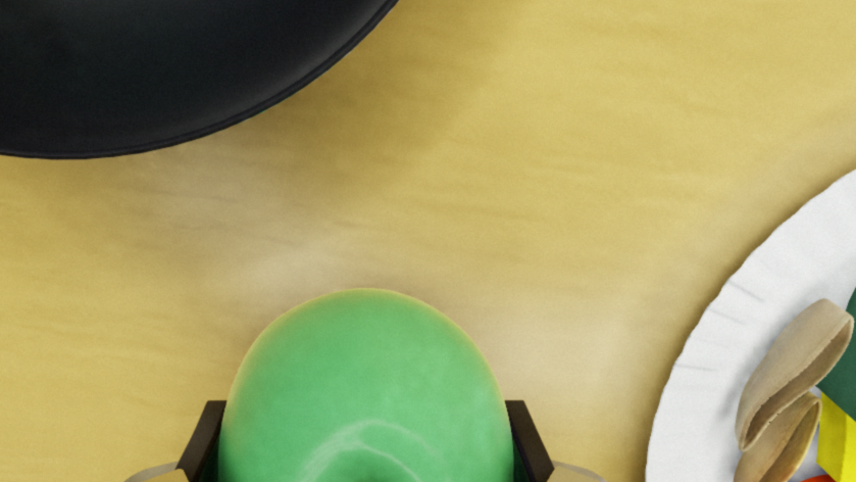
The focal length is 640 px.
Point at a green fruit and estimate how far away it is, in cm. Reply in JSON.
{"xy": [400, 404], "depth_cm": 13.4}
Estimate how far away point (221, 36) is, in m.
0.160
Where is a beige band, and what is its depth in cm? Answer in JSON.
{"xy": [764, 394], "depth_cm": 19.4}
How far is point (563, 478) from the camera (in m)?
0.131
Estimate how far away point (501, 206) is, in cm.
19.5
